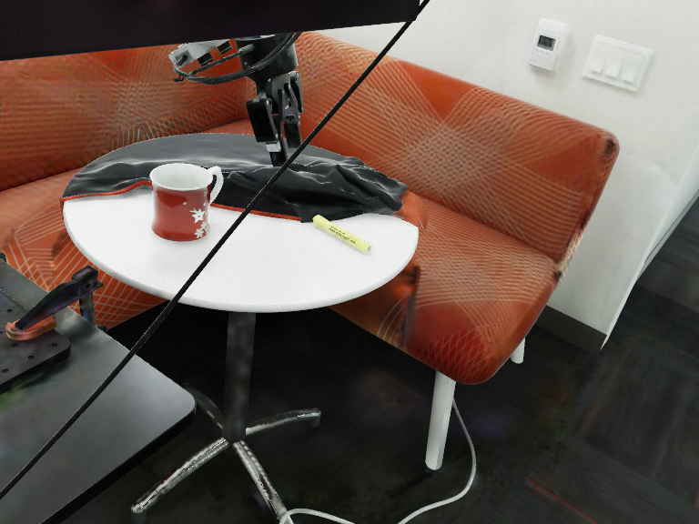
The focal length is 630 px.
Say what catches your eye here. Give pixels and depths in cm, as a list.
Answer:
- yellow marker (357,244): 102.3 cm
- mug (193,196): 93.5 cm

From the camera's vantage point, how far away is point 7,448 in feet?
1.733

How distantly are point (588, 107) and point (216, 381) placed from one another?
129.5 cm

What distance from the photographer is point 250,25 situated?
26.4 cm

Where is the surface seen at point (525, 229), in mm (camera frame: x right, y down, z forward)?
(474, -87, 1687)

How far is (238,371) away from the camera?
4.253ft

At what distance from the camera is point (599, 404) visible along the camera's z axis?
1.853 m

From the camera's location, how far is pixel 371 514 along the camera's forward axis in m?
1.425

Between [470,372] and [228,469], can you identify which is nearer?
[470,372]

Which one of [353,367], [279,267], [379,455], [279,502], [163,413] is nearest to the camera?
[163,413]

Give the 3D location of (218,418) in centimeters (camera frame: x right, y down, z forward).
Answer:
(-30.6, 36.8, 146.8)

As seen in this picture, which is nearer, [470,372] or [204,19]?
[204,19]

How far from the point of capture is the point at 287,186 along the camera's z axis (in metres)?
1.092

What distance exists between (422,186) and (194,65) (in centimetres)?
77.8

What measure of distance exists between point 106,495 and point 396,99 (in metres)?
1.255

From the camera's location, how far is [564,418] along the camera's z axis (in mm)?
1779

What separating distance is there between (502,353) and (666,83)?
2.857 ft

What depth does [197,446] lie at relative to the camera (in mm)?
1512
